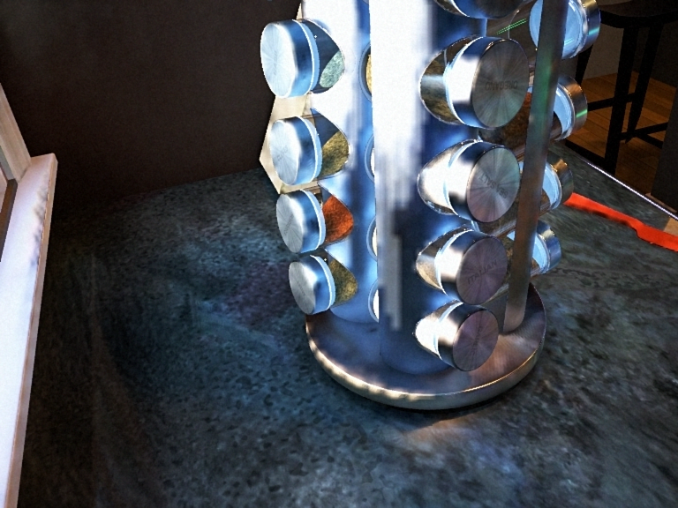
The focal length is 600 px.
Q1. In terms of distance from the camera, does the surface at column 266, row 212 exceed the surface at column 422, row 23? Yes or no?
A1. Yes.

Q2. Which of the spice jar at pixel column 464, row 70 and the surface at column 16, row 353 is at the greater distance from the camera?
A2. The surface at column 16, row 353.

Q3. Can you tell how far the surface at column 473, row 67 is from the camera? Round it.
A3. About 28cm.

